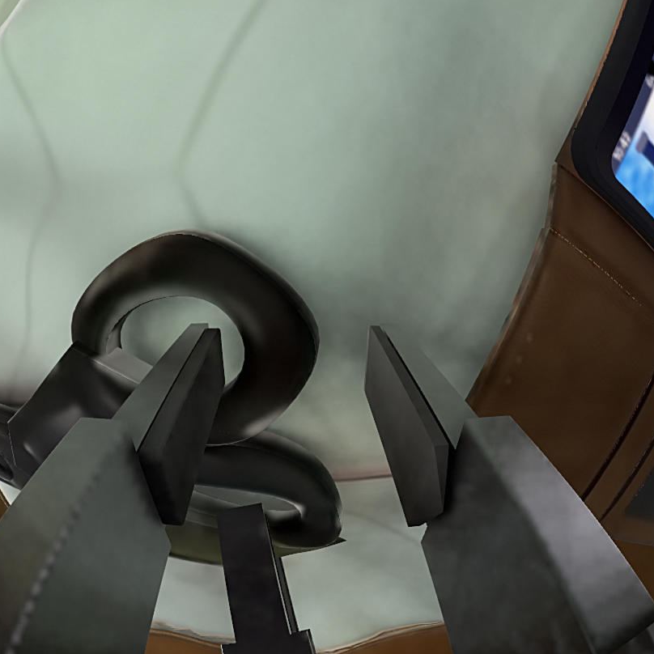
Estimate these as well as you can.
depth reading for the spot at pixel (640, 477) (mm): 86
the spot at pixel (273, 323) camera distance (mm): 72
camera range to the black scissors at (94, 384) (mm): 78
the black scissors at (94, 384) distance from the spot at pixel (273, 323) (mm): 52
depth of the spot at pixel (34, 109) (mm): 78
Distance (the spot at pixel (350, 134), the spot at pixel (267, 346)) (mm): 49
the spot at pixel (419, 363) depth from viewpoint (mm): 61
the spot at pixel (267, 346) camera depth (mm): 75
